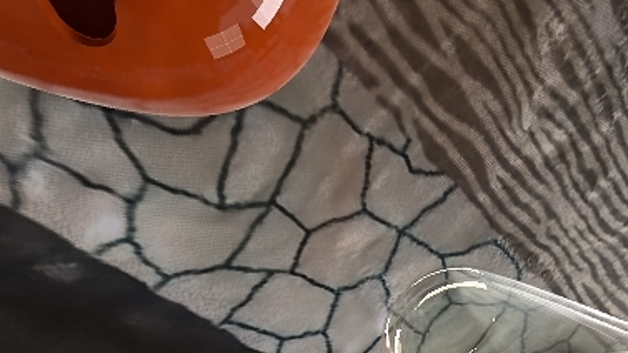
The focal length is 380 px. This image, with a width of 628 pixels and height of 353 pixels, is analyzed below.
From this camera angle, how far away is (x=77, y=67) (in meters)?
0.069

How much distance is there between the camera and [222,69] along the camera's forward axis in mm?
71

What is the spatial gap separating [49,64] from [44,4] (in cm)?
1.0

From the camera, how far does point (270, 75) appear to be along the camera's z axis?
0.257 feet

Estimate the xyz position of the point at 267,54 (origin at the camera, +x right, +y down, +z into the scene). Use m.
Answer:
(-0.007, -0.020, 0.073)

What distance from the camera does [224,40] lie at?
6.7cm

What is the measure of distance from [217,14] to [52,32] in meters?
0.023

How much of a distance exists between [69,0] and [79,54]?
47mm

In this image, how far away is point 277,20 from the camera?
69 millimetres

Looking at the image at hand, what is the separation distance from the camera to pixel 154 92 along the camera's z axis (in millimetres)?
73

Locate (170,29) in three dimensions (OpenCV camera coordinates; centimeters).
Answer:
(-2.0, -2.1, 6.4)

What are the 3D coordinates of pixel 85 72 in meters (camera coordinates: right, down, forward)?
(-0.035, -0.015, 0.069)

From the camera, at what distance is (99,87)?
7.3cm

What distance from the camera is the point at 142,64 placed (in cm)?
6.8

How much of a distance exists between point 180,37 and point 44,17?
1.7 centimetres

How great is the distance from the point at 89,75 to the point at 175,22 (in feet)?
0.060

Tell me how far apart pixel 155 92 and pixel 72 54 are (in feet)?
0.040

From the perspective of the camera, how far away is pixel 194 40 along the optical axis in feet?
0.216
